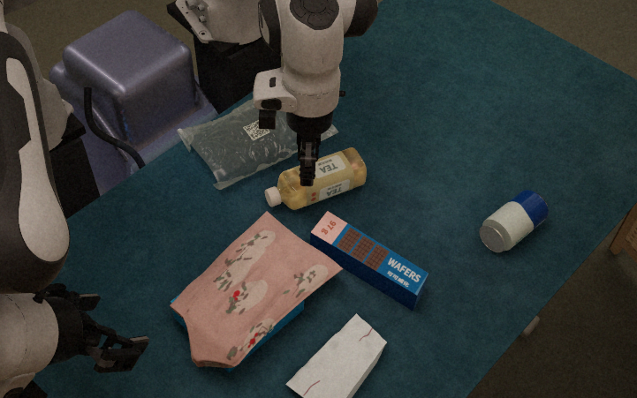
How far away does the pink floral fabric located at (215, 315) sit from the point where this was shot?
A) 1.14 m B) 1.88 m

A)

Tell me which of the yellow drink bottle located at (329, 183) and the white paper bag located at (343, 361) sits nearer to the lens.
A) the yellow drink bottle B) the white paper bag

B)

As seen in the photo, which lies farther from the camera: the spot at pixel (84, 94) or the spot at pixel (211, 93)?
A) the spot at pixel (84, 94) B) the spot at pixel (211, 93)

B)

